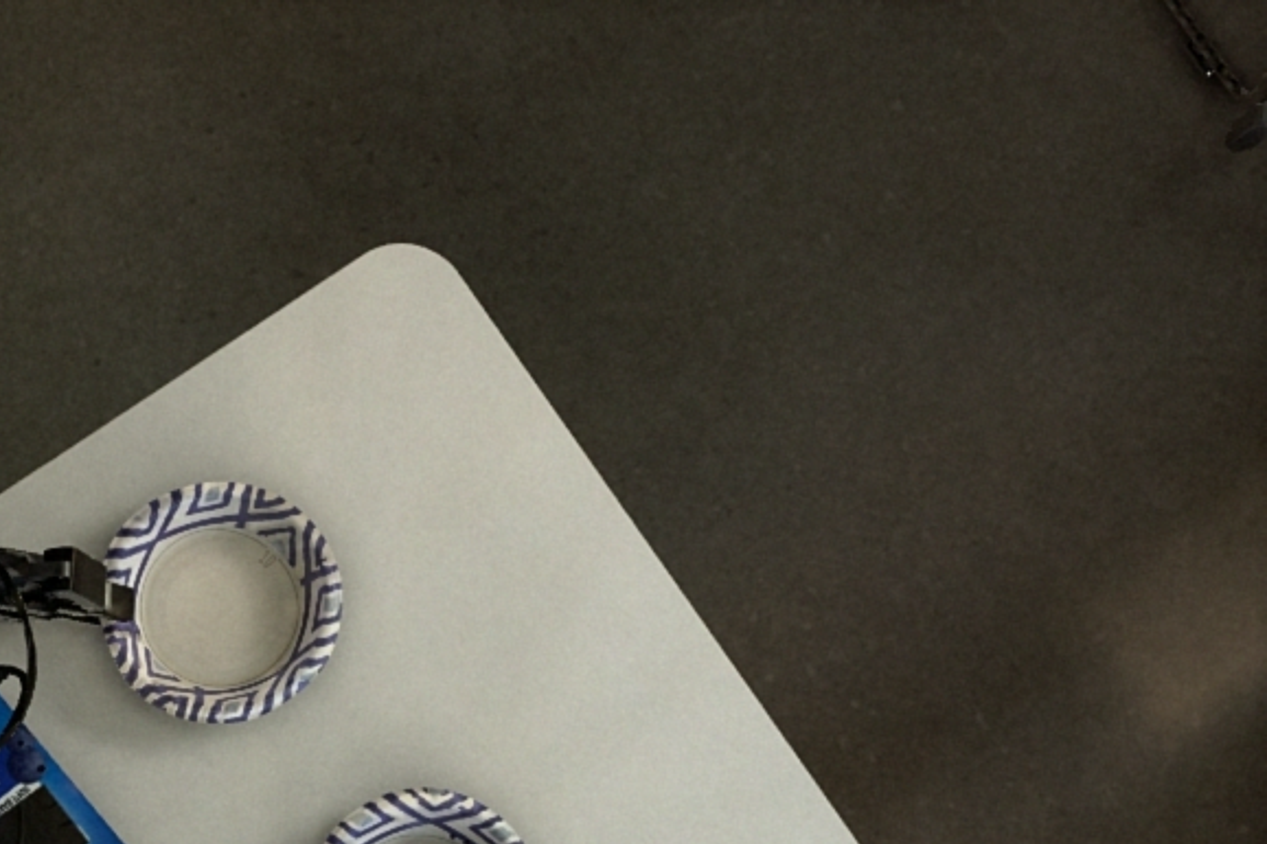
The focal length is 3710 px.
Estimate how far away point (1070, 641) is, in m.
3.17
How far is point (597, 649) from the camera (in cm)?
235.5
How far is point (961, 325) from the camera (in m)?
3.20
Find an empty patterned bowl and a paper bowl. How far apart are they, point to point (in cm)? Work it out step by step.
Empty patterned bowl: pixel (240, 597), depth ~ 233.5 cm
Paper bowl: pixel (421, 820), depth ~ 231.2 cm
Offset across the image ~ 18.2 cm
Depth offset = 233.5 - 231.2 = 2.3 cm
Straight-line distance = sqrt(offset across the image**2 + depth offset**2) = sqrt(18.2**2 + 2.3**2) = 18.3 cm
